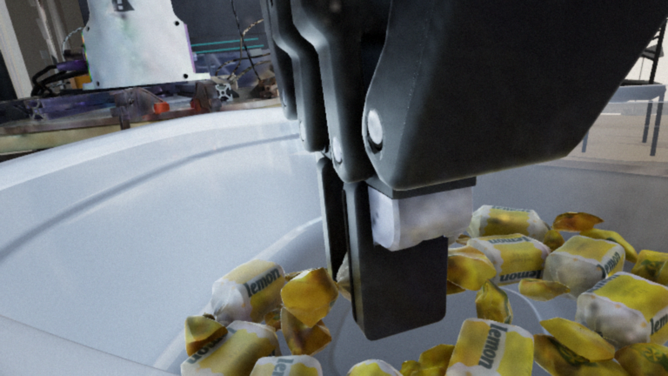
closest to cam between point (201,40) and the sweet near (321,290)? The sweet near (321,290) is the nearer one.
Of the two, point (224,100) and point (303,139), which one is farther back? Point (224,100) is more distant.
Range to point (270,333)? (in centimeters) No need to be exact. 9 cm.
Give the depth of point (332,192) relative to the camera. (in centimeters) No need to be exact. Maybe 10 cm.
